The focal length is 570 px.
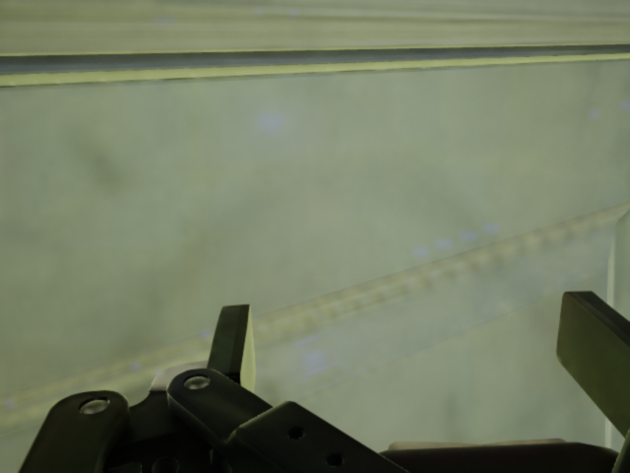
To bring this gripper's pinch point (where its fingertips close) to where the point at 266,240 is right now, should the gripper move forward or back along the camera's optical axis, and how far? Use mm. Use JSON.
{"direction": "forward", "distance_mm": 79}

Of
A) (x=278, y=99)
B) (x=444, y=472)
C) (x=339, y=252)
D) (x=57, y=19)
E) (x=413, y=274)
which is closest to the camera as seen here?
(x=444, y=472)

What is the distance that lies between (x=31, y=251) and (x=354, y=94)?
0.15m

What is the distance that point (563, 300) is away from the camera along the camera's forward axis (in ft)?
0.52

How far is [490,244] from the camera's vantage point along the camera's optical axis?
34.1 centimetres

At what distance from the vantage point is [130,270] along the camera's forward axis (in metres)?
0.22

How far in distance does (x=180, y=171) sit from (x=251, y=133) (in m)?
0.04

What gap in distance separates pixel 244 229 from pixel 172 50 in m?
0.08

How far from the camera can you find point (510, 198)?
1.132 feet

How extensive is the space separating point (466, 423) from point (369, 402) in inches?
3.29

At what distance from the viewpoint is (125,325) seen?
0.22m

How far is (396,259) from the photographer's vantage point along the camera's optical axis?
297mm

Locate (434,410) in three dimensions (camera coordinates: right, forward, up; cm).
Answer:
(6.9, 32.9, -10.0)

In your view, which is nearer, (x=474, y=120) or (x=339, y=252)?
(x=339, y=252)

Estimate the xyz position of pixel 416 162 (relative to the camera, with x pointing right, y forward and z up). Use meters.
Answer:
(0.053, 0.297, 0.038)

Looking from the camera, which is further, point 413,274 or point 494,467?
point 413,274

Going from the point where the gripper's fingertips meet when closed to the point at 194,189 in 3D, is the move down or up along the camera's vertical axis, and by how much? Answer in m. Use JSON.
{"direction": "up", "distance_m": 0.041}

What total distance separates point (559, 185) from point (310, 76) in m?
0.20

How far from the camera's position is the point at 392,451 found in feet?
0.31

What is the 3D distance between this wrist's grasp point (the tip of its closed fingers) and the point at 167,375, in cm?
7.5

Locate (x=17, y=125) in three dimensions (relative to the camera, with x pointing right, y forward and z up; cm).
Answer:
(-9.8, 19.0, 3.7)

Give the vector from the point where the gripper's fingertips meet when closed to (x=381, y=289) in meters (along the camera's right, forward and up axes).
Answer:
(0.010, 0.129, -0.005)

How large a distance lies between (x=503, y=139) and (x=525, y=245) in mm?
76

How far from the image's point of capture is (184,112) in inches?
8.75

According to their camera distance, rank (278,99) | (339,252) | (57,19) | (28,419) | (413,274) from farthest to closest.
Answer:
(413,274) > (339,252) > (278,99) > (28,419) > (57,19)

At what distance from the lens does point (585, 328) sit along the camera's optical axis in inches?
5.74

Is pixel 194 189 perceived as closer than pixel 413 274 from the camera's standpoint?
Yes
